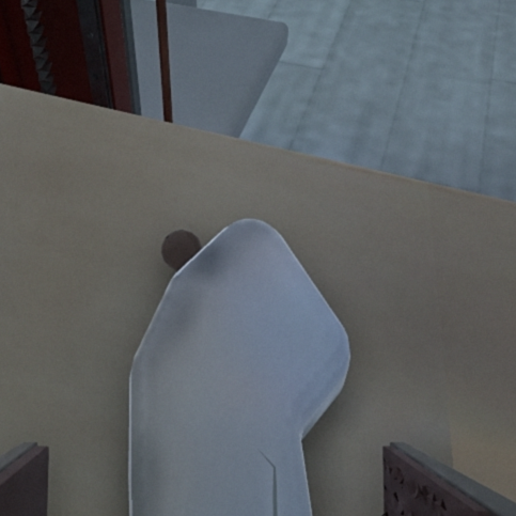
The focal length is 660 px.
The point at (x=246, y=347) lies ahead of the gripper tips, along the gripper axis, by 0.6 in.
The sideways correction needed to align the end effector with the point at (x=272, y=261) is 0.7 in to the right.
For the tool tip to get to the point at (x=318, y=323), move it 1.1 in to the right, 1.5 in up and 0.7 in forward.
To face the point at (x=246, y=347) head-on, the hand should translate 0.3 in to the right and 1.2 in up.
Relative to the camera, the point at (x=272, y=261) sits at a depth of 7.4 in.
